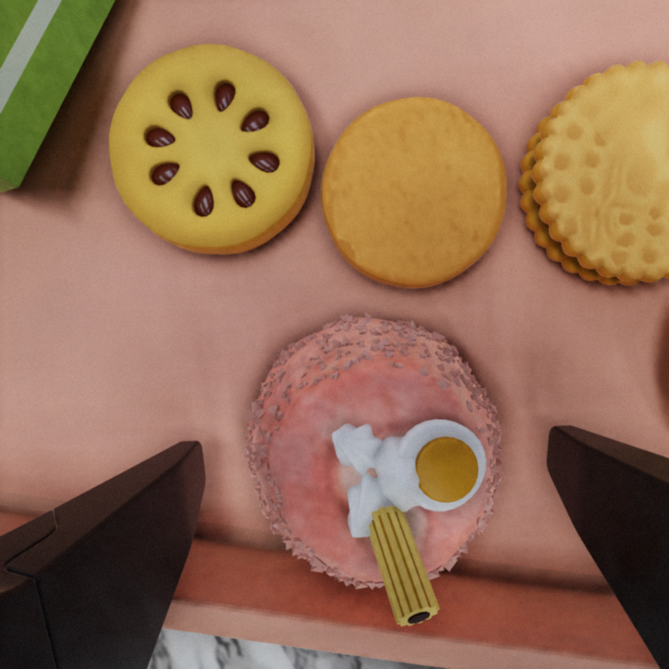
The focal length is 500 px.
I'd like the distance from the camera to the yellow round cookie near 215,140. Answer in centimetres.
10.8 centimetres
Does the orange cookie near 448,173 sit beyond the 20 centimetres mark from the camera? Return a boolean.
False
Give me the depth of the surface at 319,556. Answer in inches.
3.6 inches
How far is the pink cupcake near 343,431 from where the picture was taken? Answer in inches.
3.4 inches
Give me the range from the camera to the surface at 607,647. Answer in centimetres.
10.2 centimetres
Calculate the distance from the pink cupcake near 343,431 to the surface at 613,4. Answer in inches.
4.7 inches
